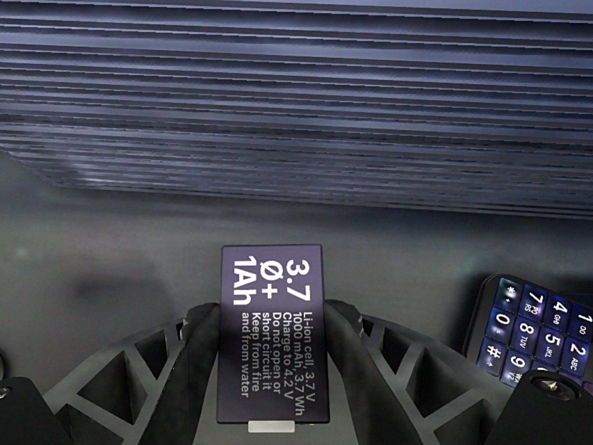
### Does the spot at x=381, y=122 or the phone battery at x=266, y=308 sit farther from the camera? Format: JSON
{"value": "spot at x=381, y=122"}

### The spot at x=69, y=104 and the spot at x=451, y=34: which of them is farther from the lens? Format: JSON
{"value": "spot at x=69, y=104"}

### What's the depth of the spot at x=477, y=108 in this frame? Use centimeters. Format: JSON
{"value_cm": 12.6}

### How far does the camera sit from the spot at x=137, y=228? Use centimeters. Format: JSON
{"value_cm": 21.5}

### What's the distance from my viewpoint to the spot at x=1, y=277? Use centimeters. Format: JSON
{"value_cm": 20.5}

